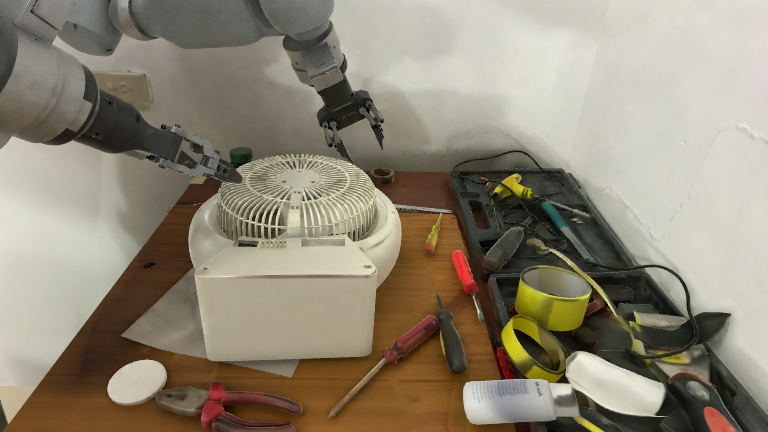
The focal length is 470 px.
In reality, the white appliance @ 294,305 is 256 mm wide.
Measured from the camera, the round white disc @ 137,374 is 501 mm away.
